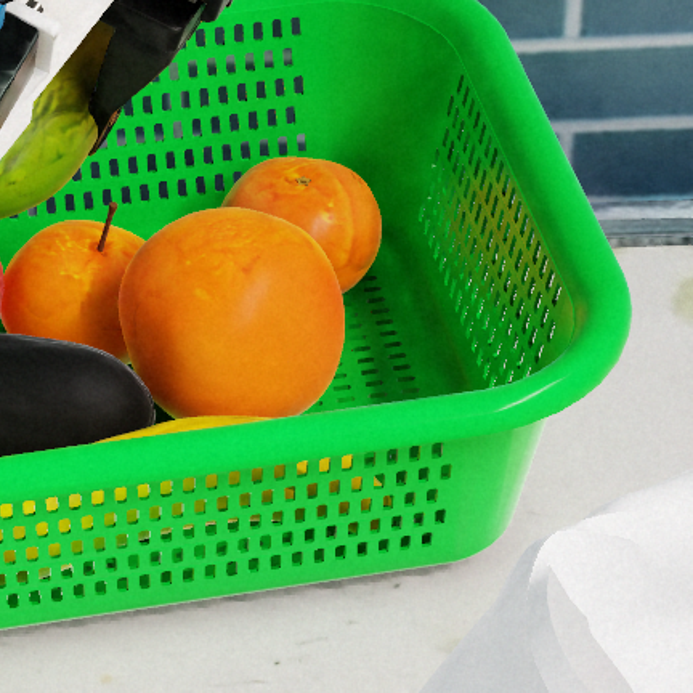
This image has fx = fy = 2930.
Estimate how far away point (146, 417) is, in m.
1.001
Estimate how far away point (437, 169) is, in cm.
107.5
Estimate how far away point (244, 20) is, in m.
1.085
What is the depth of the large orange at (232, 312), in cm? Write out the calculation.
Actual size ≈ 7.8 cm
Edges: (118, 312), (344, 312)
Size in the image = 344 - 118 = 226 px
Depth = focal length · actual size / size in the image = 2930 · 7.8 / 226 = 101.1 cm
